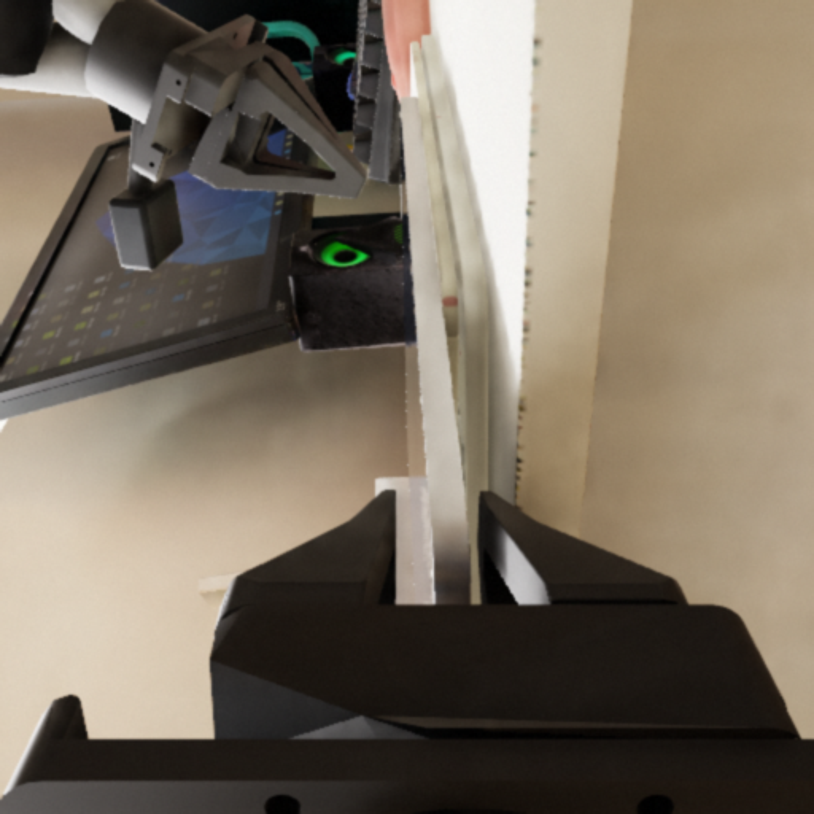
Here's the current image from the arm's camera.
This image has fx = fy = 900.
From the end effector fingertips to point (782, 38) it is 12 centimeters.
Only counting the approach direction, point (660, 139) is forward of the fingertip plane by 2 centimeters.
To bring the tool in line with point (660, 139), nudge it right.
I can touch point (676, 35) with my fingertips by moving 4 centimeters right, 10 centimeters up and 1 centimeter forward.
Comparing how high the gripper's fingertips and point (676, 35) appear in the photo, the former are lower.
